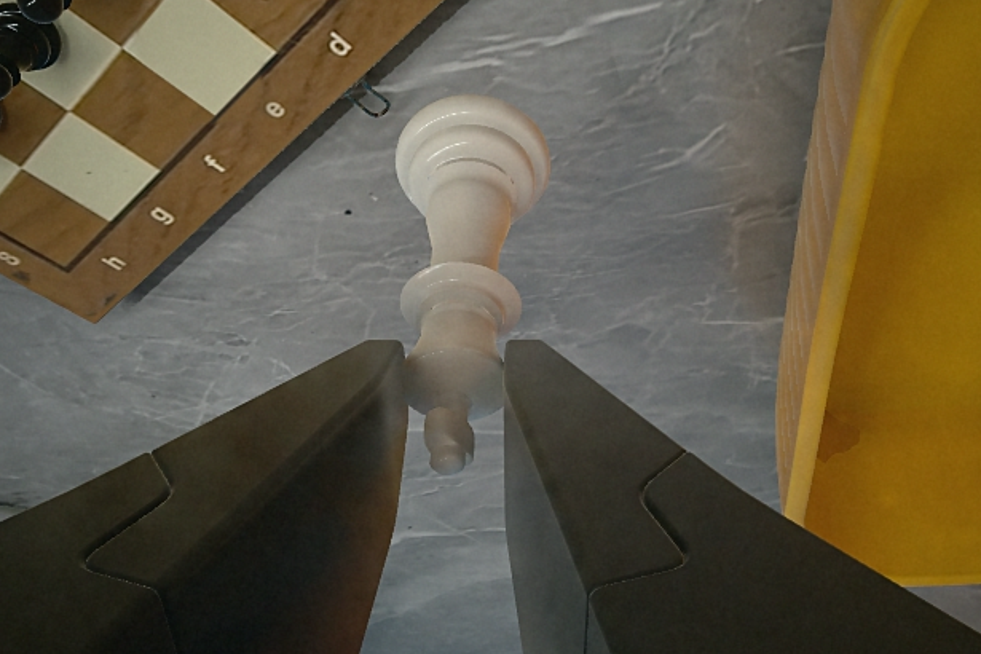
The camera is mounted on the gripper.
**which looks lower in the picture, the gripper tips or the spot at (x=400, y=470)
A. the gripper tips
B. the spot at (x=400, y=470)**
B.

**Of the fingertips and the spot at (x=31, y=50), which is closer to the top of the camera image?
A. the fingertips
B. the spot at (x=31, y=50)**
B.

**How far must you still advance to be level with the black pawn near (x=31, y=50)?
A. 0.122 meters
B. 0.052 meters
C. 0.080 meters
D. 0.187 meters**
A.

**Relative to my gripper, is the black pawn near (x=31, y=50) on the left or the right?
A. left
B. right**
A.

